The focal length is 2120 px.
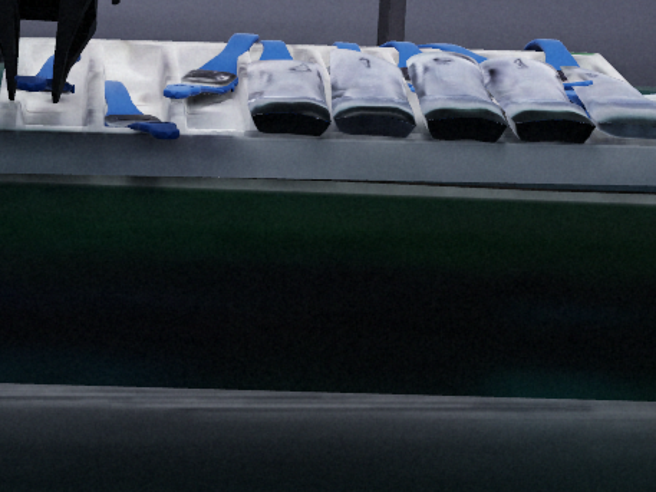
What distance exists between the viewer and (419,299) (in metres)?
1.234

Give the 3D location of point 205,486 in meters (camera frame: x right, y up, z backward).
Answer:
(-0.055, -0.110, -0.963)

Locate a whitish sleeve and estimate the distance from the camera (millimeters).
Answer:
[450, 83], 1551 millimeters

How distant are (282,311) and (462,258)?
15.8 centimetres

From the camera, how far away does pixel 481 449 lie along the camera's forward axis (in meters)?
1.019

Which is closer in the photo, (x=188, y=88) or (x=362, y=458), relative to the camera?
(x=362, y=458)

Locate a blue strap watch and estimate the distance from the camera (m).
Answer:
(147, 124), 1.422 m

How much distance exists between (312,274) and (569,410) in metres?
0.245

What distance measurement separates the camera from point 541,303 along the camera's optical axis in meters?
1.237

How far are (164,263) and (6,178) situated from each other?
20.4 centimetres

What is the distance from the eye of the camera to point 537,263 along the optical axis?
4.297 ft

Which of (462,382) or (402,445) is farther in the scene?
(462,382)

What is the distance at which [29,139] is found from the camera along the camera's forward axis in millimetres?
1434

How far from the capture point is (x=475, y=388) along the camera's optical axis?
1.102 m

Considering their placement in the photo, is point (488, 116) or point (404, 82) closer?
point (488, 116)

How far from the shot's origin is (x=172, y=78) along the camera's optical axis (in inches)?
63.18

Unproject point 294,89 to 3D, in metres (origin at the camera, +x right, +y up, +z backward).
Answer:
(-0.024, 0.113, -1.536)

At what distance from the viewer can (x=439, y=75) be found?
5.152 ft

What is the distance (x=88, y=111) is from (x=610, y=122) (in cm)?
36.8
